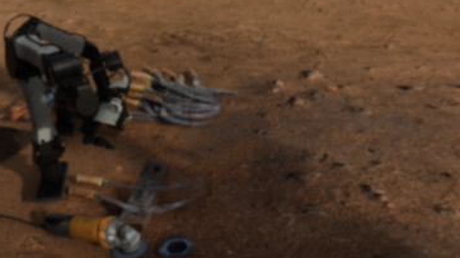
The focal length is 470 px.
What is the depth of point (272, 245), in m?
1.165
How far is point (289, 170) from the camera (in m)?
1.494
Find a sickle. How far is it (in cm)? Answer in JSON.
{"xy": [78, 179], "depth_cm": 150.9}
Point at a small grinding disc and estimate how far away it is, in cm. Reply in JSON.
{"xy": [187, 248], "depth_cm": 117.4}
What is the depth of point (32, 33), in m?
1.251
